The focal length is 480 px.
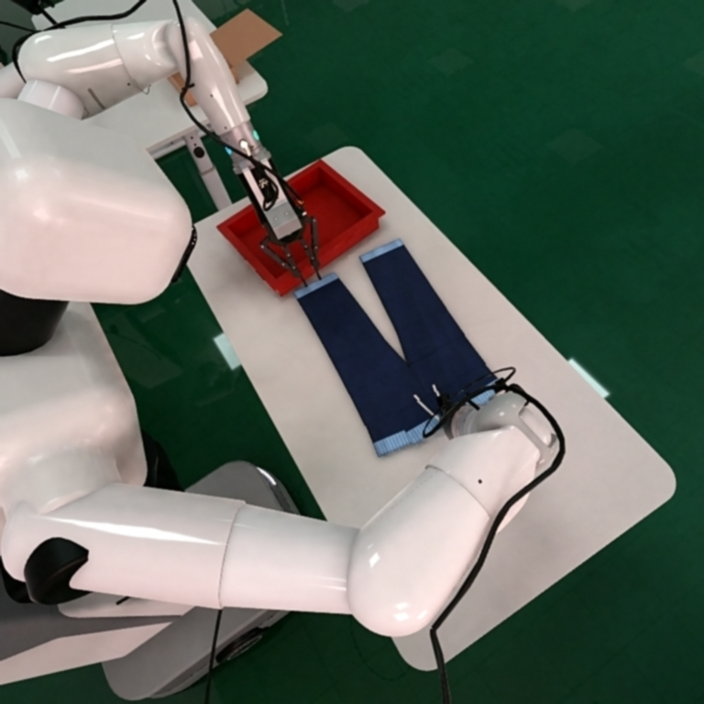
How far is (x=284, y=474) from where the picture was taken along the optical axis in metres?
1.730

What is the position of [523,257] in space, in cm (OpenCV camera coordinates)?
(73.5, -40.6, 204.2)

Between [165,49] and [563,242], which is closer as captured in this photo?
[165,49]

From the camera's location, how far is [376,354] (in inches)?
42.34

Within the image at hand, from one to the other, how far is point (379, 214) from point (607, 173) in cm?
156.9

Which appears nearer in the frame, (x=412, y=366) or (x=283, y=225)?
(x=283, y=225)

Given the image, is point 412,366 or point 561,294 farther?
point 561,294

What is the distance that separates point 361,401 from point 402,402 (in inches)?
3.48

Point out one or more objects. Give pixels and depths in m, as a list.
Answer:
- trousers (406, 410): 1.002 m

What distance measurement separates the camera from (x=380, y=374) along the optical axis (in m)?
1.051

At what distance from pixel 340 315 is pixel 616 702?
1.307 metres

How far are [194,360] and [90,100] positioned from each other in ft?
4.518

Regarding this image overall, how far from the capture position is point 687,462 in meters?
1.579

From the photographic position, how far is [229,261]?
1266 millimetres

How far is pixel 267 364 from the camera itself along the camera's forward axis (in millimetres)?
1105

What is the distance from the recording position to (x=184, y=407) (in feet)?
6.262

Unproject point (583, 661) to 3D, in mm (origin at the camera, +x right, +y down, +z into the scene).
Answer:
(662, 885, 1366)

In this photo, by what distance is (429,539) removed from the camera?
422 mm
